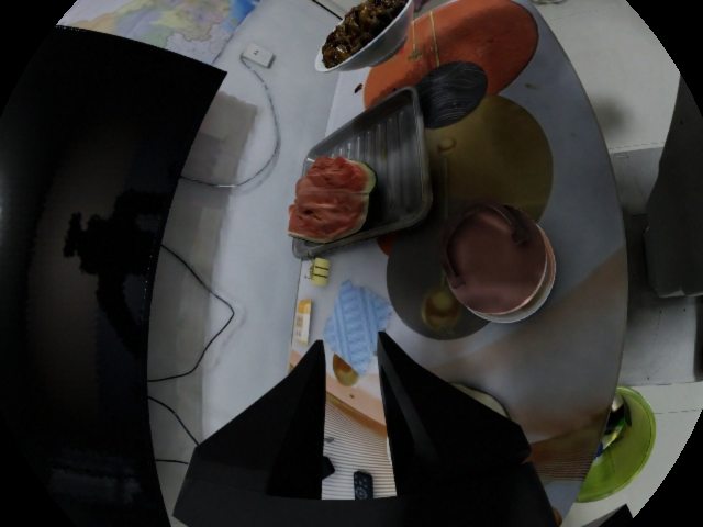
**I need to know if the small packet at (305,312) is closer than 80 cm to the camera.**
yep

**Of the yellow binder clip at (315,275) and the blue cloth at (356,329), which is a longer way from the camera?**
yellow binder clip

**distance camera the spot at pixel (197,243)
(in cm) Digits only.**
56.2

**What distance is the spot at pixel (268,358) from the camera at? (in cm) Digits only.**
66.9

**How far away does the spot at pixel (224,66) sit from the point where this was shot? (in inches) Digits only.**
23.3

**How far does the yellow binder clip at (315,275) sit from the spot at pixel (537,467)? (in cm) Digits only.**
47.0

